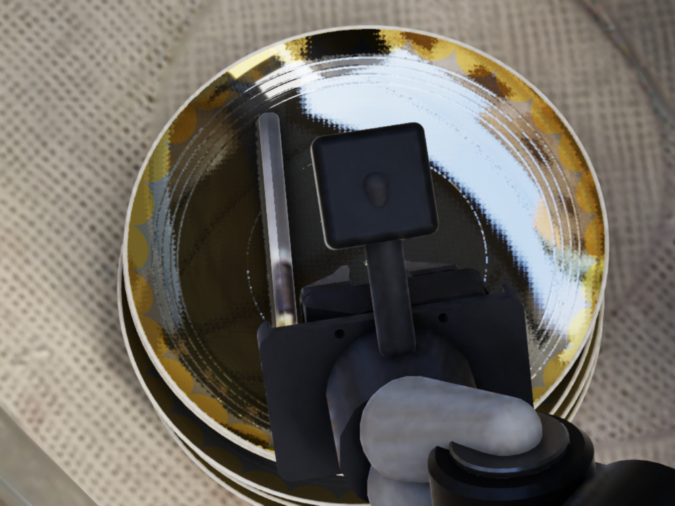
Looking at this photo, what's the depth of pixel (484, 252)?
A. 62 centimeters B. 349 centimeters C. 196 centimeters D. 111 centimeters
D
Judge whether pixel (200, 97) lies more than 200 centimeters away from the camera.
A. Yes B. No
B
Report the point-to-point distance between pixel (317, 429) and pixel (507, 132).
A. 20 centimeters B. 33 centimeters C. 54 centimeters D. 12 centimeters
A
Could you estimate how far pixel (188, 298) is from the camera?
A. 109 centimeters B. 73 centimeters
A
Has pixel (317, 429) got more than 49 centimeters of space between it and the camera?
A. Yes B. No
A
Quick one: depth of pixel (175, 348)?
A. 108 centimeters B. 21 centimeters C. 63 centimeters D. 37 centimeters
A
